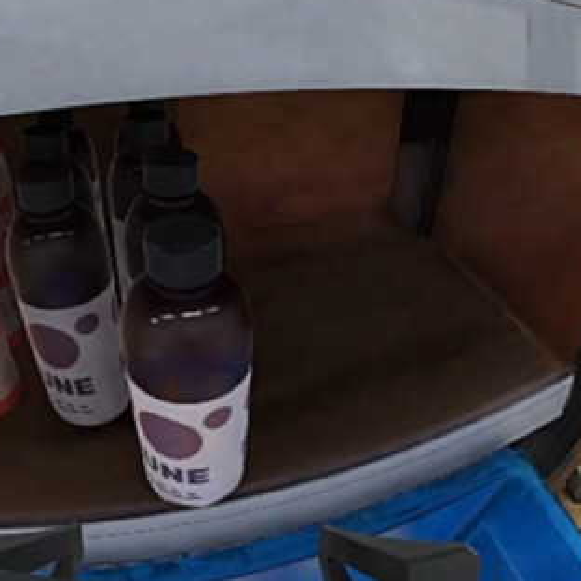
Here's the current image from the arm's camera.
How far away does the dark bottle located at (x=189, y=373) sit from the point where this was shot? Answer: 20.1 cm.
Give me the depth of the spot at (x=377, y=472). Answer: 32.6 cm.
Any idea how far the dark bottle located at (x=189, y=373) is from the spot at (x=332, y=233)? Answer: 40.8 cm.
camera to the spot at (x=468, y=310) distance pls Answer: 48.1 cm.
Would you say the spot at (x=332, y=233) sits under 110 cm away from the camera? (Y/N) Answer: Y.
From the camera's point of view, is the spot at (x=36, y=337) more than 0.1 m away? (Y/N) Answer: Y.
